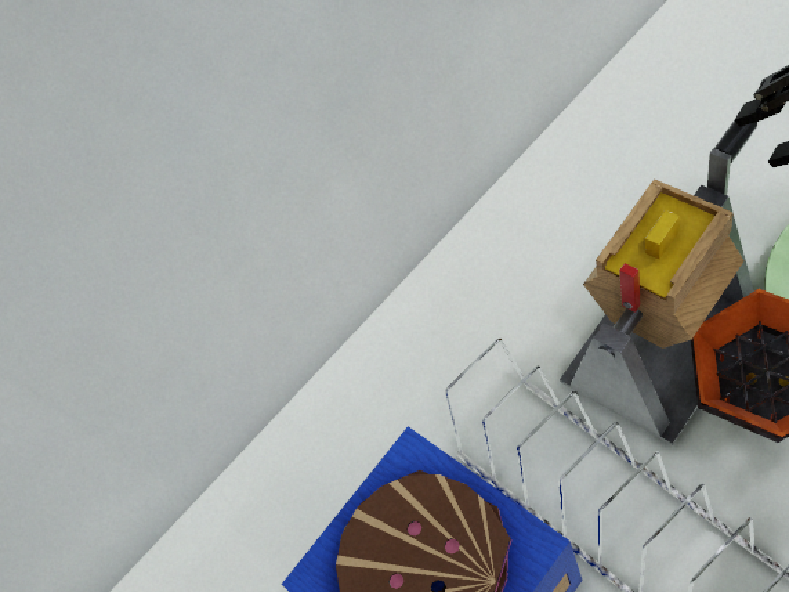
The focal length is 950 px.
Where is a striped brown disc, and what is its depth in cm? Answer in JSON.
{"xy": [469, 581], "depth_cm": 60.5}
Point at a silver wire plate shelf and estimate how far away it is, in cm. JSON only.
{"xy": [581, 552], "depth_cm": 72.0}
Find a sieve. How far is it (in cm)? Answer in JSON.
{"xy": [726, 321], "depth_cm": 71.0}
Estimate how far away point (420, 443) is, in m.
0.672
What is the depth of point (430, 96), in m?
0.756
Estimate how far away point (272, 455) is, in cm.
82.7
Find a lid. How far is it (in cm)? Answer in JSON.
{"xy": [657, 269], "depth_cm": 64.1}
